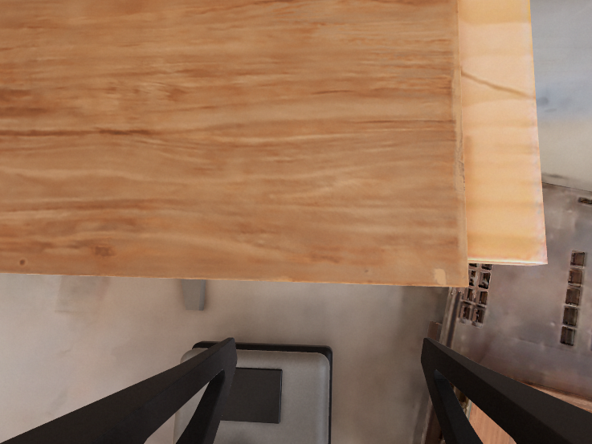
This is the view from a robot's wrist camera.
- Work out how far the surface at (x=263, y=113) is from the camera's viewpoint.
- About 21.4 centimeters
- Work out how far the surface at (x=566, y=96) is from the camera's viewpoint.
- About 96.9 centimeters
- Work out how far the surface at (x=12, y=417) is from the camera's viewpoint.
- About 106.2 centimeters
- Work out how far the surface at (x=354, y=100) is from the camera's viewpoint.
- About 20.2 centimeters
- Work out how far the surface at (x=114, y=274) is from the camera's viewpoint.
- About 20.3 centimeters
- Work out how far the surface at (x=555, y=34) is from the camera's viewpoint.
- About 104.5 centimeters
